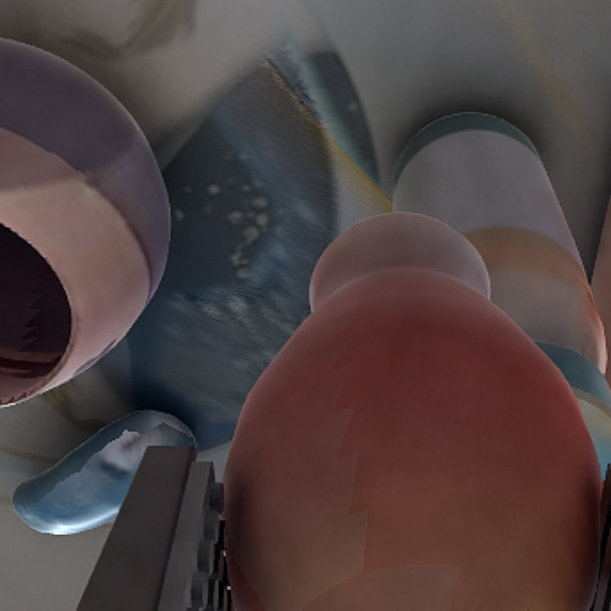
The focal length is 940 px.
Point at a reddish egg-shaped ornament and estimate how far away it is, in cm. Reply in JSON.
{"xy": [414, 565], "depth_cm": 8.1}
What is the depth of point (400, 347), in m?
0.094
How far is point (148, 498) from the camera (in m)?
0.088
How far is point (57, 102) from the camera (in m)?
0.266
